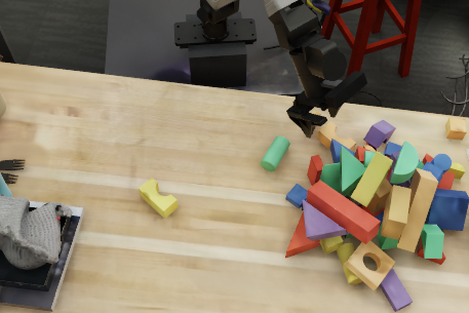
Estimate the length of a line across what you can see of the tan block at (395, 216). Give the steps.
Actual size ~ 10.1 cm
Endpoints: (392, 237), (400, 186)
Apparent size = sqrt((400 - 392)**2 + (237 - 186)**2) = 52 px
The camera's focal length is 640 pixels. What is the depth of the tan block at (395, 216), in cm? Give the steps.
Depth = focal length * actual size / apparent size = 640 * 10.1 / 52 = 124.3 cm
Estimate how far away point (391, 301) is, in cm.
123.4
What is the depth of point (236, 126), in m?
1.44
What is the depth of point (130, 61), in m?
1.69
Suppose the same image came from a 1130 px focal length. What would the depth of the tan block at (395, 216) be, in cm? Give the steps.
Depth = focal length * actual size / apparent size = 1130 * 10.1 / 52 = 219.5 cm
